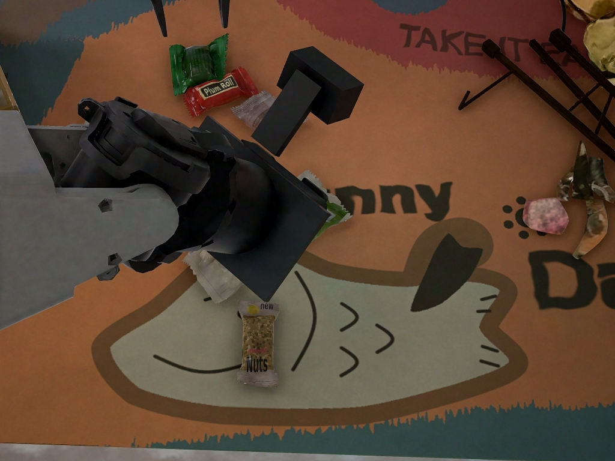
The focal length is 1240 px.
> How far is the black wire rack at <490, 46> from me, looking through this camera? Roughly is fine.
110 centimetres
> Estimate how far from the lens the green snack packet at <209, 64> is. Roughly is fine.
107 centimetres
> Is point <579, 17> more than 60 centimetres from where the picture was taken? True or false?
True
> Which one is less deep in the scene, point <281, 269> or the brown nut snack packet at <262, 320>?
Point <281, 269>
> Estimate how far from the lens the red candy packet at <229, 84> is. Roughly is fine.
106 centimetres
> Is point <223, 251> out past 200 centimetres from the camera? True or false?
False
